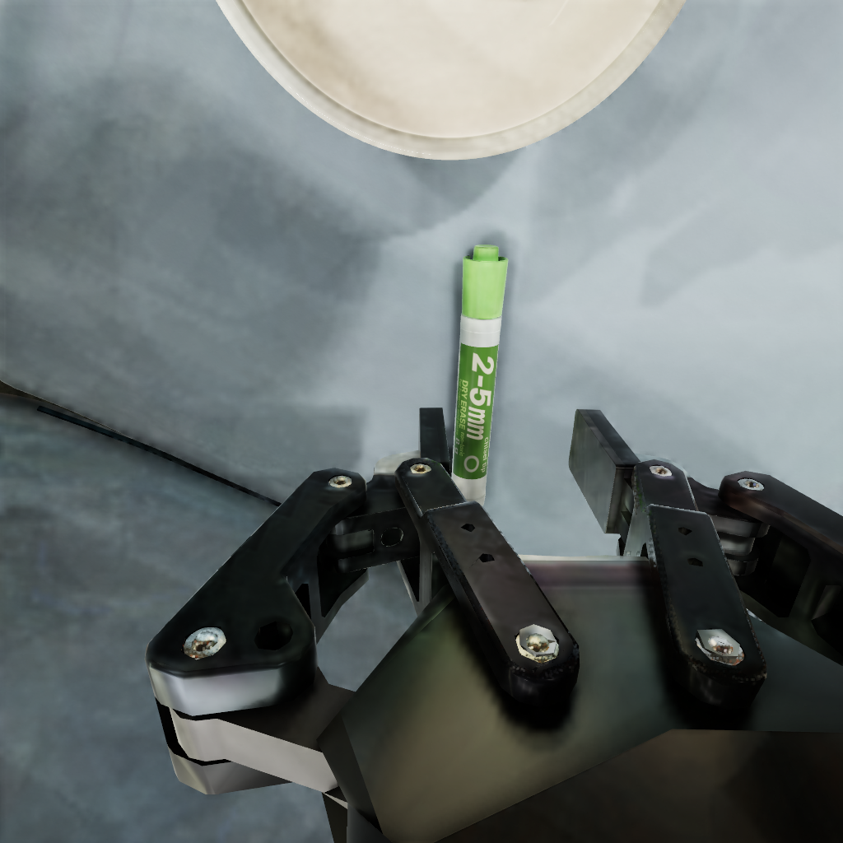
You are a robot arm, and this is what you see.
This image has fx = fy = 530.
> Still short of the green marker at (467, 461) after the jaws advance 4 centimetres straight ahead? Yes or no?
yes
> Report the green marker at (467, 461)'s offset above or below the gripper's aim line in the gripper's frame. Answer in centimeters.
4.1 centimetres down
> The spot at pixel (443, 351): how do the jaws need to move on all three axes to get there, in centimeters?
1.7 centimetres left, then 0.6 centimetres up, then 6.8 centimetres forward
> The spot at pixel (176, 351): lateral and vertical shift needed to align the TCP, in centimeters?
13.2 centimetres left, then 0.7 centimetres up
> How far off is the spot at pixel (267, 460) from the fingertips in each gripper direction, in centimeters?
10.1 centimetres left, then 4.9 centimetres down, then 7.2 centimetres forward
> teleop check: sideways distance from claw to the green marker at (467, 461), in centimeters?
0.6 centimetres left
